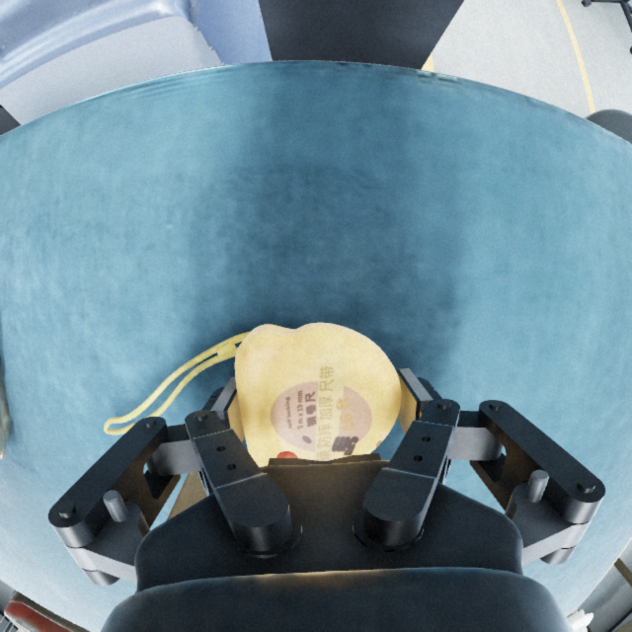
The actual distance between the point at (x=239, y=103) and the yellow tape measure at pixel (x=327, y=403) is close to 151 millimeters.
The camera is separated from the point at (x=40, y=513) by 198 millimeters.
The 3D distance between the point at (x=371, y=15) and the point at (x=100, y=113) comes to 199 millimeters.
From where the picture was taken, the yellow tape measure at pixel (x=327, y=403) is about 123 millimeters away.
